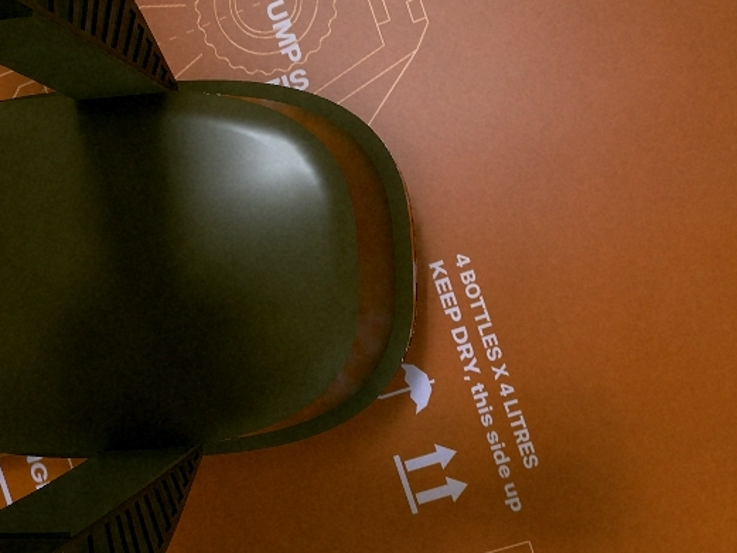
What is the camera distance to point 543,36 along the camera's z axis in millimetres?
239

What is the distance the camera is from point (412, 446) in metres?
0.248

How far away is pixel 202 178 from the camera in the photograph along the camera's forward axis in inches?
6.95

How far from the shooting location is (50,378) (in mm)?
184

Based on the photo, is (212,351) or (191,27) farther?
(191,27)

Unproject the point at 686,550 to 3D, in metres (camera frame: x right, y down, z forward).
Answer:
(0.116, 0.100, 0.237)

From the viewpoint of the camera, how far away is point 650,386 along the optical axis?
237 millimetres

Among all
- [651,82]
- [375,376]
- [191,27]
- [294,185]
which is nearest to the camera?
[294,185]

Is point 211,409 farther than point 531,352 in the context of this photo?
No

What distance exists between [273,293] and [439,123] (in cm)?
10.6

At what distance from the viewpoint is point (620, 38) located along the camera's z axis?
23.5cm

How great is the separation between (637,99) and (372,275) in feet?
0.406

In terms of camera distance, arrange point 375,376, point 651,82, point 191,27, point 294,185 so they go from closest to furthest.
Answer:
point 294,185
point 375,376
point 651,82
point 191,27

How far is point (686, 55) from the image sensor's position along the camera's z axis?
233 millimetres

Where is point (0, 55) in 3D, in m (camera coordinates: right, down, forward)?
(-0.082, -0.049, 0.146)

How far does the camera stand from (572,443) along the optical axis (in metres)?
0.241

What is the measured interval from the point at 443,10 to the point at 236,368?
153 mm

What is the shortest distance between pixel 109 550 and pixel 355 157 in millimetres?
120

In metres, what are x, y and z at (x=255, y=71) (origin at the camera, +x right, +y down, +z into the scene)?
(-0.043, -0.078, 0.252)

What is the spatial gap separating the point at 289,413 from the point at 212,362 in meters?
0.025

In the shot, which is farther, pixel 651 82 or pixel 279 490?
pixel 279 490

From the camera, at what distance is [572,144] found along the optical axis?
0.782ft

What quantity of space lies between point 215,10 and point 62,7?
0.410 feet
